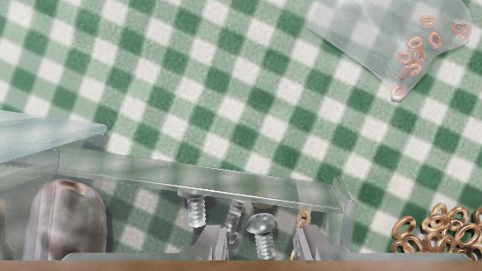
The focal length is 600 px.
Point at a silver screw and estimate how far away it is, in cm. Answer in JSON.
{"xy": [259, 223], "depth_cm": 20.3}
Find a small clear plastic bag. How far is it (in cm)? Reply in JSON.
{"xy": [392, 23], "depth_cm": 20.7}
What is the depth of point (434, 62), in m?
0.212
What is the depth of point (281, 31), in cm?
21.4
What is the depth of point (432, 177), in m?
0.214
